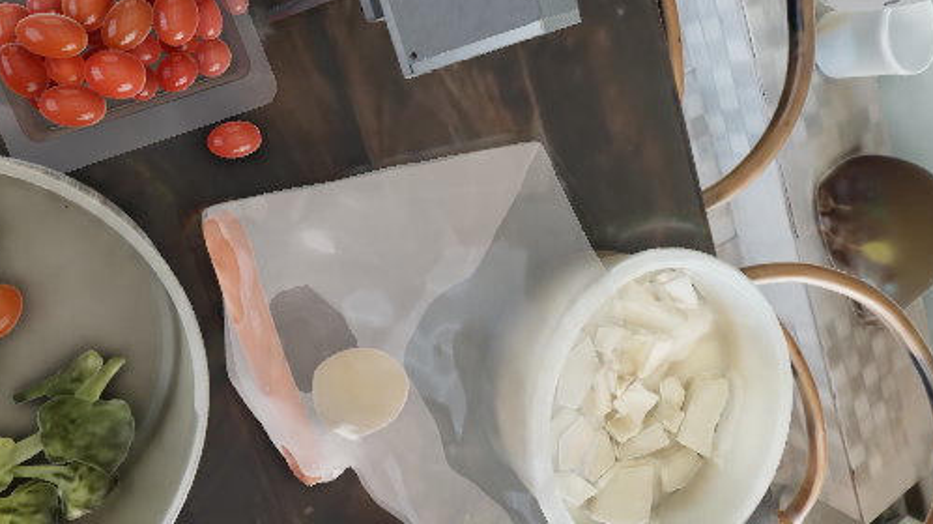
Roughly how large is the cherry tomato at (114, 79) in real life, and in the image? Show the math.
True size: about 2.6 cm
Opposite edges: (114, 50), (114, 99)
Apparent size = 99 - 50 = 49 px
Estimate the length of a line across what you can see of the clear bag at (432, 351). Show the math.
True size: about 23.8 cm
Opposite edges: (235, 388), (622, 316)
Apparent size = sqrt((622 - 235)^2 + (388 - 316)^2) = 394 px
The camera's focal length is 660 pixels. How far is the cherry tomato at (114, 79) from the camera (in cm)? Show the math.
Depth = focal length * true size / apparent size = 660 * 2.6 / 49 = 35.0 cm
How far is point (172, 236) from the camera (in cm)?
42.0
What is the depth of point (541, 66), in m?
0.523
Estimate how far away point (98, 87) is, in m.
0.366
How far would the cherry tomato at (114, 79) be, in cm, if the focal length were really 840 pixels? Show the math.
Depth = focal length * true size / apparent size = 840 * 2.6 / 49 = 44.6 cm
